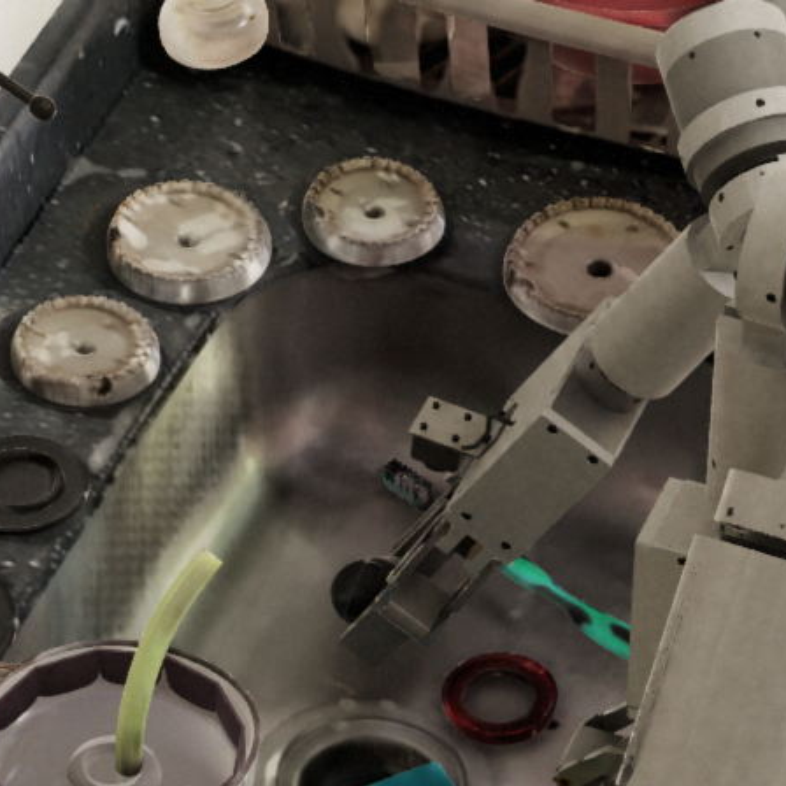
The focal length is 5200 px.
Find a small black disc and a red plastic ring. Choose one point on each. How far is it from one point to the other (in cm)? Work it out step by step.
Small black disc: pixel (51, 495), depth ≈ 243.7 cm
Red plastic ring: pixel (548, 688), depth ≈ 252.8 cm
Offset in the image plane ≈ 25.7 cm
Depth offset = 252.8 − 243.7 = 9.1 cm
Straight-line distance = √(offset in the image plane² + depth offset²) = √(25.7² + 9.1²) = 27.3 cm
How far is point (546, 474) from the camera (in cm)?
236.4
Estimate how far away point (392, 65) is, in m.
2.677
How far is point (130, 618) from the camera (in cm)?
251.8
